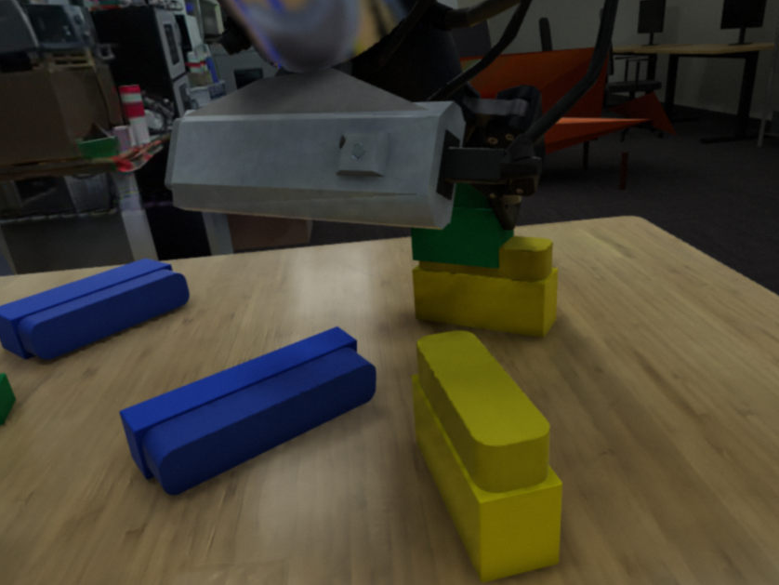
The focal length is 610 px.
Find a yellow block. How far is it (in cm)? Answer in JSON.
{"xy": [455, 414], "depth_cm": 22.7}
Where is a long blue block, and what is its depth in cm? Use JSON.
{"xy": [48, 337], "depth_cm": 42.2}
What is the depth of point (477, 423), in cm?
21.7
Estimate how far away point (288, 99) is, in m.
0.24
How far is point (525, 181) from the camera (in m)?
0.33
